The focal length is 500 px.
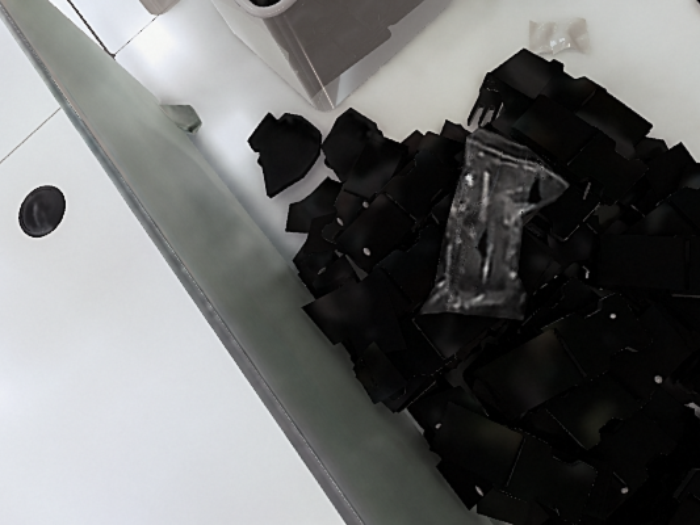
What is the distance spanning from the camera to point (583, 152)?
0.43 metres

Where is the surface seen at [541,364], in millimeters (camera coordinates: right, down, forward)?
(135, 71, 350)

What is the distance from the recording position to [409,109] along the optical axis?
55.1 cm

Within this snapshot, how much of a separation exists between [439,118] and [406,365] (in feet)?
0.96

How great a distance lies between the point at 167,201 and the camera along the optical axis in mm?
293

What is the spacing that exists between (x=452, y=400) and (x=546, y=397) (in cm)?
7.6

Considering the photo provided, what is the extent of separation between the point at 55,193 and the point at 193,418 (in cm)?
35.2

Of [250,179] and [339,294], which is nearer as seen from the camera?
[339,294]

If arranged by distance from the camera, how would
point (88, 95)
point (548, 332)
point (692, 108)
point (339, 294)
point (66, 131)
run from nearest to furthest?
point (88, 95) → point (548, 332) → point (339, 294) → point (692, 108) → point (66, 131)

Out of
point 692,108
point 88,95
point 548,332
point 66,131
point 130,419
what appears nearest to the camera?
point 88,95

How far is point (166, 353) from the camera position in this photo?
1.807 feet

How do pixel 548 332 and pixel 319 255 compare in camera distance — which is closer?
pixel 548 332

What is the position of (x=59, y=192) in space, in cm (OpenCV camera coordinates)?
(-37.6, -9.1, 63.6)

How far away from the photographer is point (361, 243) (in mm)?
427

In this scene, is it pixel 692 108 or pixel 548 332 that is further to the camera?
pixel 692 108

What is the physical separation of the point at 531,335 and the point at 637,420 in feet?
0.37

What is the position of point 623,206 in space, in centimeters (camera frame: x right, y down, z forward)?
(25.0, -5.1, 45.7)

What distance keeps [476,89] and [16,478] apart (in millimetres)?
673

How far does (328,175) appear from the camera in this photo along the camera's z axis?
55.5 centimetres

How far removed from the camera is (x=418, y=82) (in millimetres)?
556

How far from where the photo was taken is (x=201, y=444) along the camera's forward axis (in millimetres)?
517

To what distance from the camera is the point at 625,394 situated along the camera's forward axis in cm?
35.9

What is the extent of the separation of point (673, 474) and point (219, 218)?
0.41 meters
